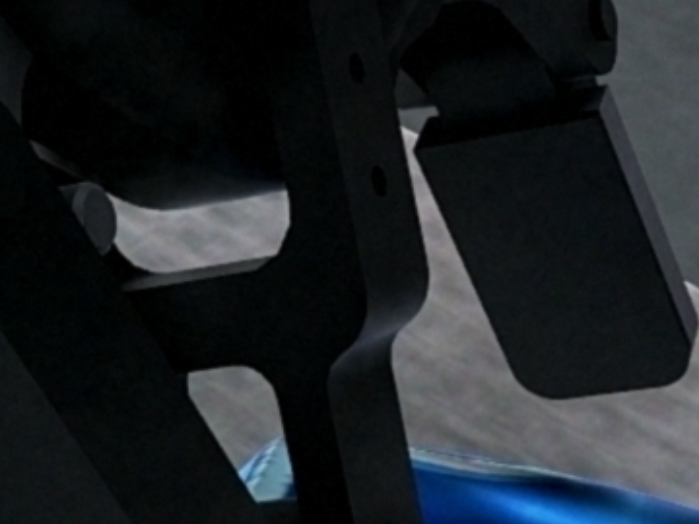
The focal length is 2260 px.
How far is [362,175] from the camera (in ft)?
0.574

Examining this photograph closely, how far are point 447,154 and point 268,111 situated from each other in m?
0.074

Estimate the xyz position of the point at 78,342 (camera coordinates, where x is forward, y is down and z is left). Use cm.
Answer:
(14.6, 0.5, 1.7)

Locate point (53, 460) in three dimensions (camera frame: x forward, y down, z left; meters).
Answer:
(0.146, 0.013, 0.019)

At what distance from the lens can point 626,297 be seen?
0.255m

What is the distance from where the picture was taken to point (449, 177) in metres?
0.252

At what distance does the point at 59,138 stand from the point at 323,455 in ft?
0.105

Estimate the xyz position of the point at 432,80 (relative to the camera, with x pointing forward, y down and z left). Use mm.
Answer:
(246, -20, -9)

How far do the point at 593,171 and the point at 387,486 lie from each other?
0.073 meters

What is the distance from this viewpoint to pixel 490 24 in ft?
0.794

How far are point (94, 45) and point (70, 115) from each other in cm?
1.9

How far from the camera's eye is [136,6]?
16.1 centimetres

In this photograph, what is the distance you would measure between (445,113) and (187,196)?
0.067 metres

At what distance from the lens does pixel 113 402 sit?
0.149m

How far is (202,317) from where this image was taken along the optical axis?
17.9 cm

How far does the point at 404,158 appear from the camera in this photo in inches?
7.18

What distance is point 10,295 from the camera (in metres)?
0.141

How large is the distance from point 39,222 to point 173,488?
0.022 metres
